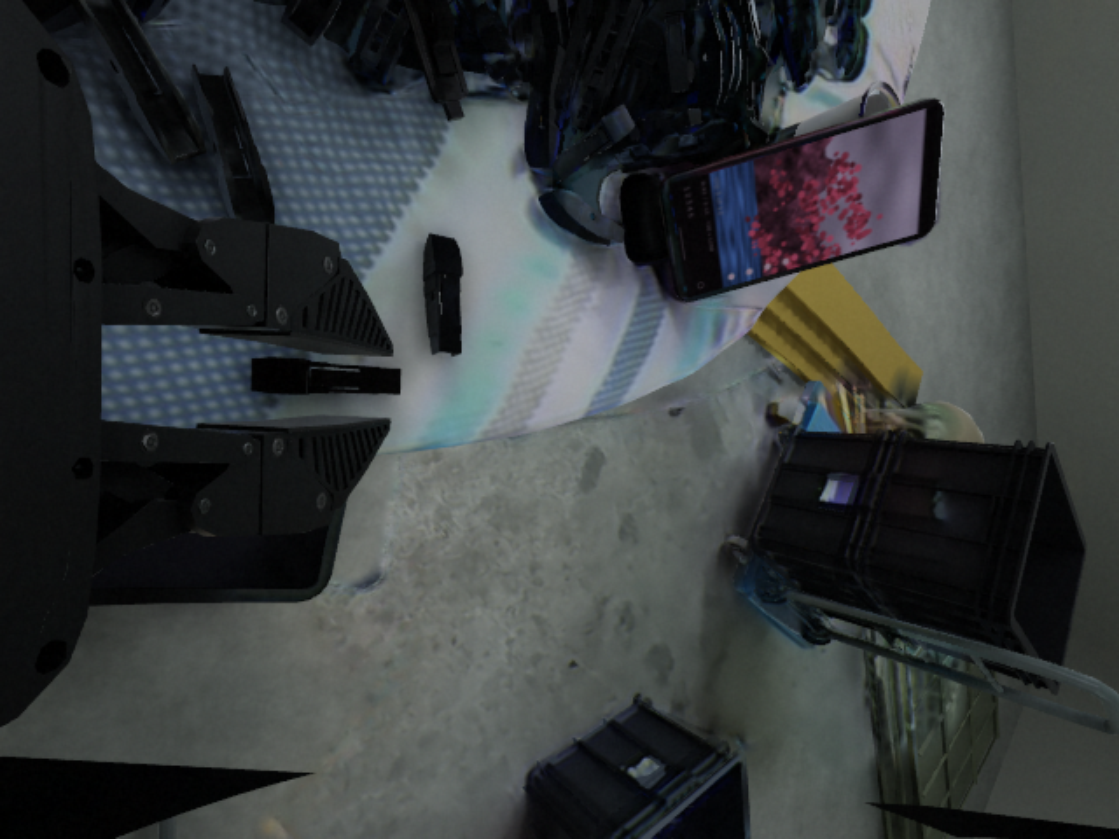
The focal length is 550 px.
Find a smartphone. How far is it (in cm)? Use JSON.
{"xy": [806, 189], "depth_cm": 31.4}
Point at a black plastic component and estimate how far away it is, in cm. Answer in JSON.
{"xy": [261, 205], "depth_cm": 20.2}
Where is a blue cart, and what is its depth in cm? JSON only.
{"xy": [785, 607], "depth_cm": 174.0}
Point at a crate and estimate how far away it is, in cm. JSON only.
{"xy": [820, 492], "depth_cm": 154.9}
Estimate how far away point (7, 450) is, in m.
0.060
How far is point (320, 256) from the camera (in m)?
0.152
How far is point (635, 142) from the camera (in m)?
0.315
